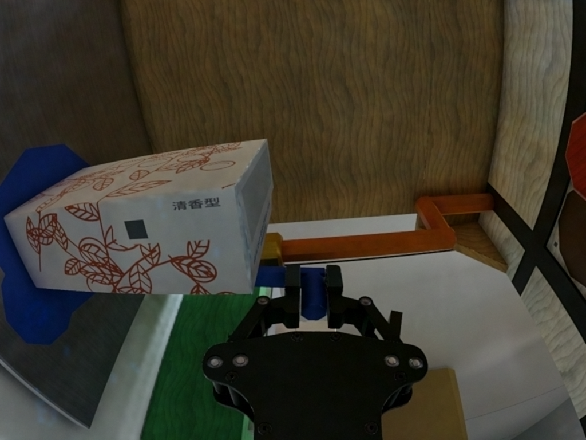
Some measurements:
How far from the camera would you say the small white box at (156, 213) is? Give it in millimetres. Answer: 79 mm
The point at (251, 193) closer than the point at (186, 93)? Answer: yes
i need the depth for the point at (87, 358)
Give it in millimetres. Answer: 121 mm
If I'm looking through this camera, how far away is the point at (233, 417)? Give it in millimetres. Answer: 173 mm
Given 200 mm, is the point at (40, 337) nearer the camera than that? Answer: yes
How distant is the small white box at (156, 213) from the point at (80, 139)? Give it in millimetres. Answer: 100 mm
I need to know which is nearer the camera, the point at (80, 139) or the point at (475, 62). Answer: the point at (80, 139)
Please estimate how far the point at (87, 358) lies from the point at (475, 62). Give it in millimetres. Answer: 297 mm
